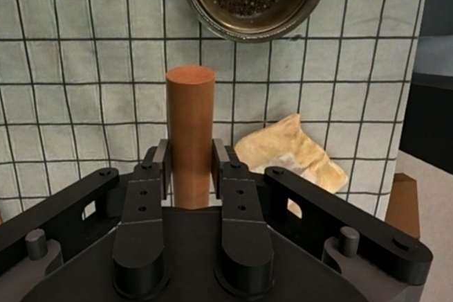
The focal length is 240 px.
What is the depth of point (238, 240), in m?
0.06
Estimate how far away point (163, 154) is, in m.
0.13
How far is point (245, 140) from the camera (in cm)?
27.4
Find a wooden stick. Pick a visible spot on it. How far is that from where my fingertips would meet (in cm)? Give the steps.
Where the fingertips would meet: pixel (190, 156), depth: about 15.5 cm
Wooden stick: pixel (186, 122), depth: about 12.6 cm
Forward = object depth - fingertip depth = 12.6 - 15.5 = -2.9 cm
Right of the fingertips: about -0.2 cm
Down from the fingertips: about -2.2 cm
Straight-line distance = sqrt(forward^2 + right^2 + down^2) = sqrt((-2.9)^2 + (-0.2)^2 + (-2.2)^2) = 3.6 cm
